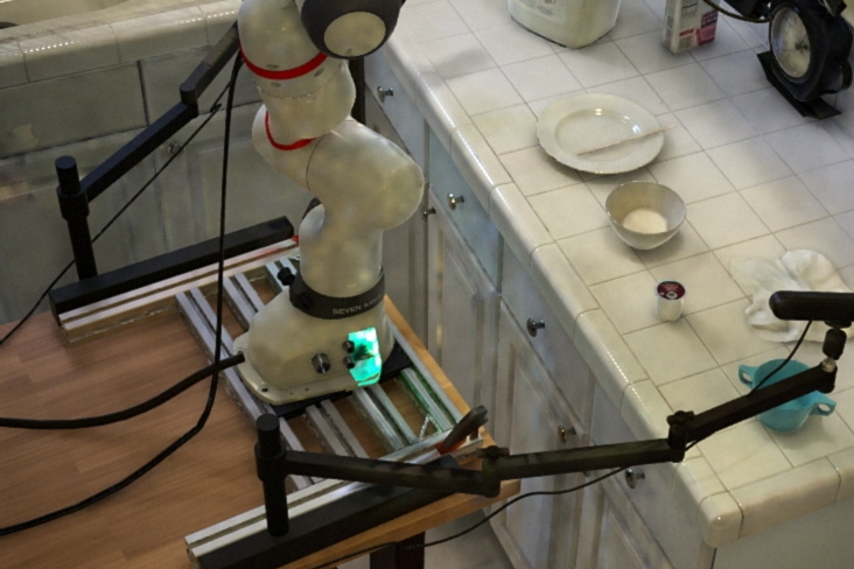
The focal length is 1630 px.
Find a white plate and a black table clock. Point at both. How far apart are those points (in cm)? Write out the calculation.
White plate: pixel (573, 134), depth: about 270.9 cm
Black table clock: pixel (818, 42), depth: about 269.1 cm
Offset across the image: about 43.0 cm
Depth offset = 270.9 - 269.1 = 1.8 cm
Total distance = sqrt(offset across the image^2 + depth offset^2) = sqrt(43.0^2 + 1.8^2) = 43.0 cm
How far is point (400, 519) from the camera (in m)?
2.18
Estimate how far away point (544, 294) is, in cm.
251.7
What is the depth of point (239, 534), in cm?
209.1
